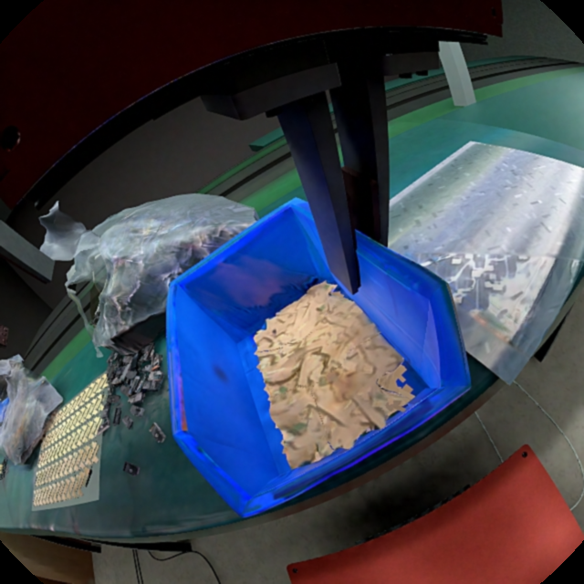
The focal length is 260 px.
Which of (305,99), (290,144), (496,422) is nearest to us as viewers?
(305,99)

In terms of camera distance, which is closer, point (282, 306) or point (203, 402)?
point (203, 402)

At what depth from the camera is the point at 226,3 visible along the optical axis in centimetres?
2.4

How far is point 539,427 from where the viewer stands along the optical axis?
449 mm

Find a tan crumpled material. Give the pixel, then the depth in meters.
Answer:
[313,349], 0.149 meters

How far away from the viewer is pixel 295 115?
62 millimetres

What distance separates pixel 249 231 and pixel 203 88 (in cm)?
12.0

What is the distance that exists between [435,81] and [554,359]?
1.174 meters

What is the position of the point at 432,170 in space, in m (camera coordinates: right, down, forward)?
(0.156, -0.135, 0.243)

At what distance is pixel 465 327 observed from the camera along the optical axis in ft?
0.392

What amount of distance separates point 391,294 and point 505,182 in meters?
0.195

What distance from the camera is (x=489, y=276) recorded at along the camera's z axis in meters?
0.127

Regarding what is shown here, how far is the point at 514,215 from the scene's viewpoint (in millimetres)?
143

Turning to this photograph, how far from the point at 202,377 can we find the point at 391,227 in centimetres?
17.5

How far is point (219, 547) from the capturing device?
0.604 metres

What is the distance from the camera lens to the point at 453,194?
0.627 ft

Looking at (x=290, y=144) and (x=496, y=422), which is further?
(x=496, y=422)

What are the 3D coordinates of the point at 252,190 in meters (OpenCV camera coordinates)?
(-0.087, -0.224, 0.548)
